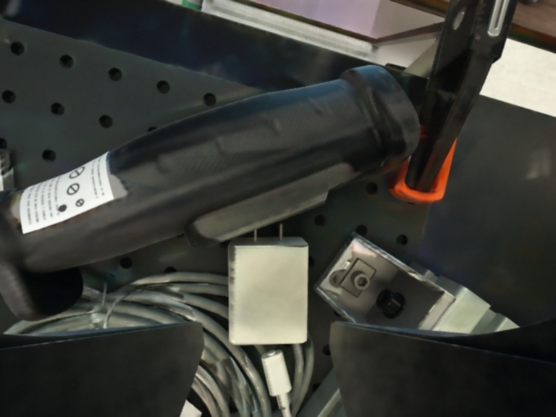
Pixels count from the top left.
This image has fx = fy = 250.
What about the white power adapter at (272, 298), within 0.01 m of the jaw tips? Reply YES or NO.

NO

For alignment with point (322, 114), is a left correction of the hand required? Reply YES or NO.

NO

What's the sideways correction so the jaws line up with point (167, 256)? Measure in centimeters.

Left by 5.8 cm

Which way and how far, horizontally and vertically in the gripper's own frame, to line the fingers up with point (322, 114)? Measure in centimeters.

Right by 2.2 cm / up by 7.7 cm

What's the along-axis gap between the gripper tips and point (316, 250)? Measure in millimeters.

56 mm

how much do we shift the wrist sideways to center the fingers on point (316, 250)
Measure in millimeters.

Right by 26 mm

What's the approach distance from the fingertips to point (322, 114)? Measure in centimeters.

3.4 cm

